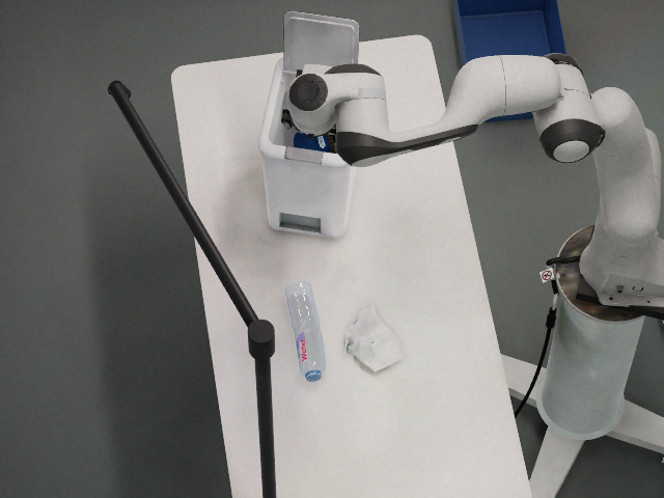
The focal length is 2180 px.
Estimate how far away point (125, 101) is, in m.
3.607
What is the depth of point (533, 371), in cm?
521.7
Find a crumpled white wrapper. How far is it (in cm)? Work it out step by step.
Position in the image: (368, 327)
Endpoints: (353, 354), (390, 328)
Span in pixels = √((390 - 353)² + (354 - 328)²) = 45 px
Actual span ≈ 9.7 cm
Depth = focal length · actual span / span in pixels = 2180 · 9.7 / 45 = 469.9 cm
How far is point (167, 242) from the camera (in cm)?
550.9
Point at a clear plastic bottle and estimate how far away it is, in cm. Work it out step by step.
Position in the image: (305, 351)
Endpoints: (292, 331), (320, 325)
Span in pixels = √((320 - 292)² + (331 - 325)²) = 29 px
Actual span ≈ 5.8 cm
Depth = focal length · actual span / span in pixels = 2180 · 5.8 / 29 = 436.0 cm
